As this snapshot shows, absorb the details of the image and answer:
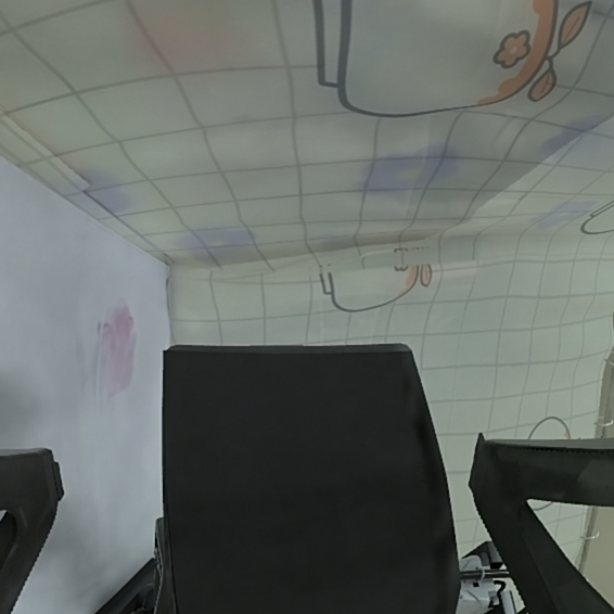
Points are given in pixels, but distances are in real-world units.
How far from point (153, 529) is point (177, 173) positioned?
0.477m

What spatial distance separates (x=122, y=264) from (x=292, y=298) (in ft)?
0.836

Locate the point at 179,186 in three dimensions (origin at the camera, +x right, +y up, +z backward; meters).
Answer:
(-0.122, 0.115, -0.347)

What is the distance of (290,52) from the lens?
185 millimetres

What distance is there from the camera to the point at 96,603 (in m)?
0.290

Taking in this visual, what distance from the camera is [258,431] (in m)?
0.071

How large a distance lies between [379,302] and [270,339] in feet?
0.611

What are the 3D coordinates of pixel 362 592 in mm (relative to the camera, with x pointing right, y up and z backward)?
(13, -60, -67)

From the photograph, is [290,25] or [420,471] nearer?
[420,471]

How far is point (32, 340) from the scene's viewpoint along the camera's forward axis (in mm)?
250

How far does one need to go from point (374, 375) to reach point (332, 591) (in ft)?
0.154

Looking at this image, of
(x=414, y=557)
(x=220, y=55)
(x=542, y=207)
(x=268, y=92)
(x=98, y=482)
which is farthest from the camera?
(x=542, y=207)

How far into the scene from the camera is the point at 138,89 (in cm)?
20.2

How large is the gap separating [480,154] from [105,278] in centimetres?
40.2

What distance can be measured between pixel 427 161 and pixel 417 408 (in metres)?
0.327

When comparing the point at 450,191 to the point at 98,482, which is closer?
the point at 98,482

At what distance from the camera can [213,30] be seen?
163mm

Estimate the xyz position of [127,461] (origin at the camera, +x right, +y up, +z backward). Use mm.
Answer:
(-209, -191, -410)

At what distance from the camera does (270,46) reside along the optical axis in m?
0.179

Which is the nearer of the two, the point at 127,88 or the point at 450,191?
the point at 127,88

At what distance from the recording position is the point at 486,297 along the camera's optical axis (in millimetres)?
646

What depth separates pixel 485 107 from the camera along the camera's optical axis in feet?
0.853

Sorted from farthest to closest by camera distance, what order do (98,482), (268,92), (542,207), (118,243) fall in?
(542,207) → (118,243) → (98,482) → (268,92)
